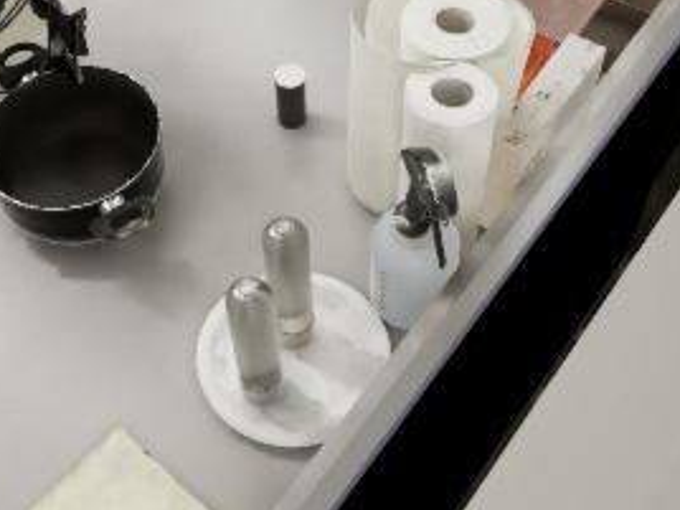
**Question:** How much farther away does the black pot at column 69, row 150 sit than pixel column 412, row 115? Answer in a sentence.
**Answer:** The depth offset of the black pot at column 69, row 150 relative to pixel column 412, row 115 is 0.31 m.

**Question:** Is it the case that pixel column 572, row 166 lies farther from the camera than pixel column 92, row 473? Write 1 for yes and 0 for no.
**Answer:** 1

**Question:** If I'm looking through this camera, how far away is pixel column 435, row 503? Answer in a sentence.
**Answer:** From the lens, pixel column 435, row 503 is about 1.87 m away.

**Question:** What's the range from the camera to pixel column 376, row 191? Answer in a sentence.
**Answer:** From the lens, pixel column 376, row 191 is about 1.35 m away.

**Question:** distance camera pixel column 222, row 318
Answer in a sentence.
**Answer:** In this image, the depth of pixel column 222, row 318 is roughly 1.29 m.

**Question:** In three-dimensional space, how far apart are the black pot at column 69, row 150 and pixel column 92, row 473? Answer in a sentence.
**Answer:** A straight line from the black pot at column 69, row 150 to pixel column 92, row 473 would be 0.48 m long.

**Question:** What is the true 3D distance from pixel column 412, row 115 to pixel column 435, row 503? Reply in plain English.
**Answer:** Straight-line distance, pixel column 412, row 115 to pixel column 435, row 503: 0.92 m.

